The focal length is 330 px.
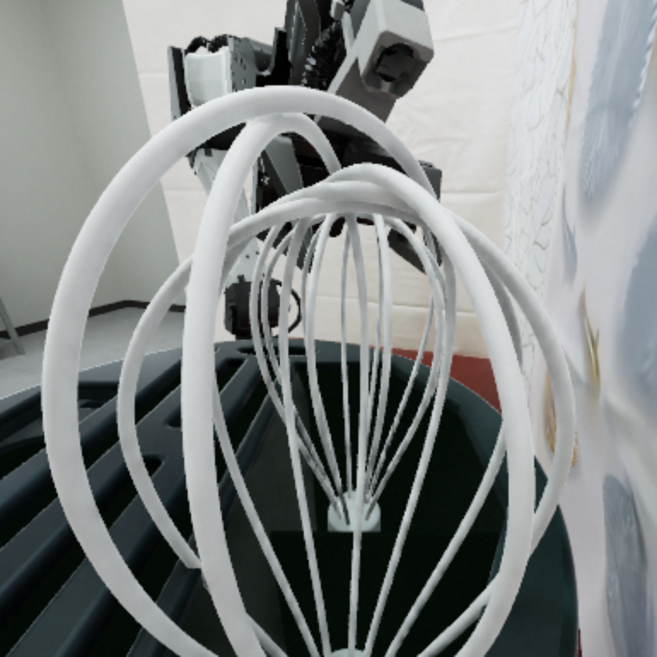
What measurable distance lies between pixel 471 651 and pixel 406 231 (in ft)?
0.23

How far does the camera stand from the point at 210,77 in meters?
0.45

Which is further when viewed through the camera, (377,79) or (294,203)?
(377,79)

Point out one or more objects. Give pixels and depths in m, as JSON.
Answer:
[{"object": "white whisk", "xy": [386, 299], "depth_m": 0.066}]

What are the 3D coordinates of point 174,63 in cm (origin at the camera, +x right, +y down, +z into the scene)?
(-18.5, -32.4, 49.7)

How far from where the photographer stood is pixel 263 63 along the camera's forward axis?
0.33 m

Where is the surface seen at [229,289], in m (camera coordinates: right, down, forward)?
(-0.143, -0.049, 0.543)

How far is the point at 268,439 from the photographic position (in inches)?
3.56

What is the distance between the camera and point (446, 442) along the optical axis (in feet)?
0.37

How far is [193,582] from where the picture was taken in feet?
0.16

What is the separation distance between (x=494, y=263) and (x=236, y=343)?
0.415 feet

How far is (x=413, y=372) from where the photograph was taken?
109 mm

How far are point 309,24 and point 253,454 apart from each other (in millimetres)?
282

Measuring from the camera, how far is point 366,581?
0.301 ft

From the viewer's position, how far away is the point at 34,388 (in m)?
0.11

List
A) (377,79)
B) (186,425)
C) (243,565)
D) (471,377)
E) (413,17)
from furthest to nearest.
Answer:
(471,377), (377,79), (413,17), (243,565), (186,425)

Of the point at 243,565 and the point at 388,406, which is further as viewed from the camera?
the point at 388,406

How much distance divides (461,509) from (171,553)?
0.14 metres
